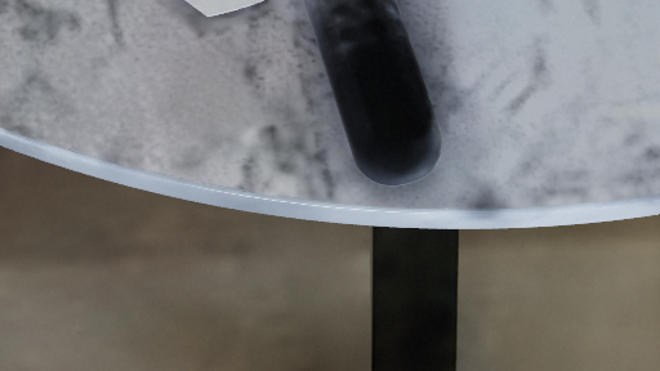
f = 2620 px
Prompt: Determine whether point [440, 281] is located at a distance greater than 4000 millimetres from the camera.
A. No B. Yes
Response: A

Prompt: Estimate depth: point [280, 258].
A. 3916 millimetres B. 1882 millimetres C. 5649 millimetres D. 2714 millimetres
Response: B

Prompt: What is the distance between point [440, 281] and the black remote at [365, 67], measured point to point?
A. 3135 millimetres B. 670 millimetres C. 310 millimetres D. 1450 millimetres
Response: B

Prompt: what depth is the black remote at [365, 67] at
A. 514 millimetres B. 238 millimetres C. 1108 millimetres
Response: C

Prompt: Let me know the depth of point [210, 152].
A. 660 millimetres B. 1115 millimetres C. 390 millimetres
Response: B

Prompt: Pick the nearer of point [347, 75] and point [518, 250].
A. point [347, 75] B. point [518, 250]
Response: A

